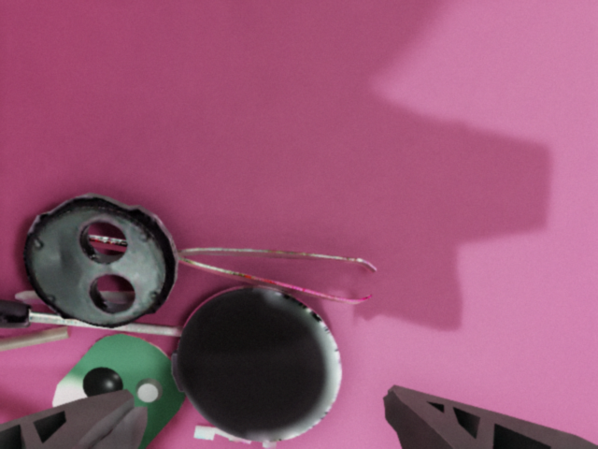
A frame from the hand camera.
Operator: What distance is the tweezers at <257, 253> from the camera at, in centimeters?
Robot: Around 13.9 centimeters
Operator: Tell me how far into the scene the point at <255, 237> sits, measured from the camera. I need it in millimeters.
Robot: Around 142 millimeters
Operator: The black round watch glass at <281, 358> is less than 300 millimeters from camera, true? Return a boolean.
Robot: True
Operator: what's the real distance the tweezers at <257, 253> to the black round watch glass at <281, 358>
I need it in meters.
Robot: Around 0.025 meters
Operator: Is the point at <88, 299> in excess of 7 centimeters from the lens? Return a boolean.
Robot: True
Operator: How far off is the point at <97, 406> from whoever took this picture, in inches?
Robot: Around 4.2 inches
